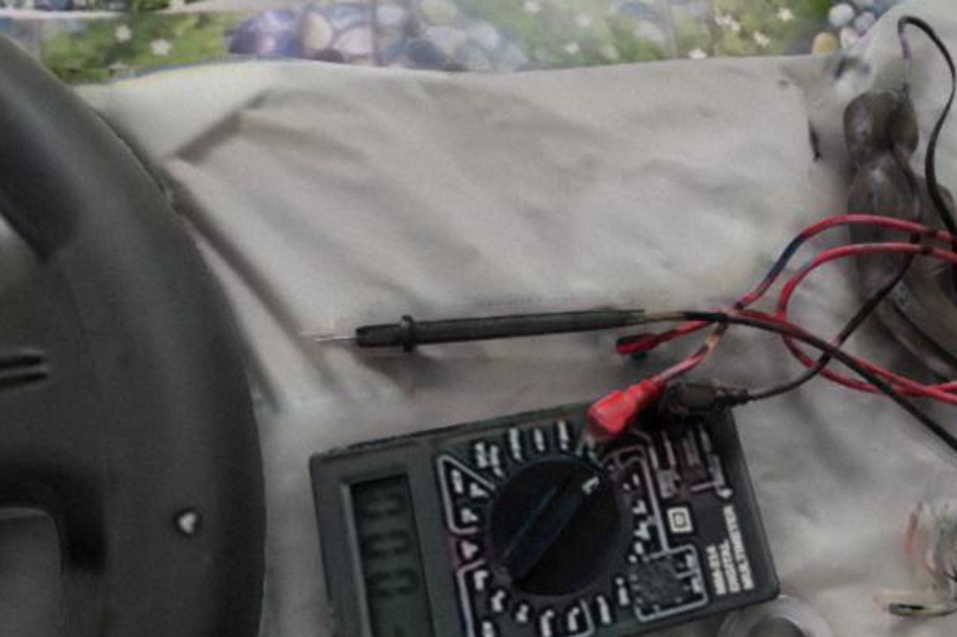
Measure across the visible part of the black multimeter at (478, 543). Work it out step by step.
Physical span ≈ 12.6 cm
Endpoints: (326, 583), (749, 472)
Span in pixels = √((749 − 326)² + (583 − 472)²) = 437 px
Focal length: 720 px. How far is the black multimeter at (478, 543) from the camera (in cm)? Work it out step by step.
Distance = focal length × physical span ÷ span in pixels = 720 × 12.6 ÷ 437 = 20.8 cm
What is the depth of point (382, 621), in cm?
19.7
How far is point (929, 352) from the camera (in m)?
0.260
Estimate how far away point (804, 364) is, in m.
0.249
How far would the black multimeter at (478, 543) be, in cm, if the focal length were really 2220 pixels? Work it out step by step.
Distance = focal length × physical span ÷ span in pixels = 2220 × 12.6 ÷ 437 = 64.0 cm
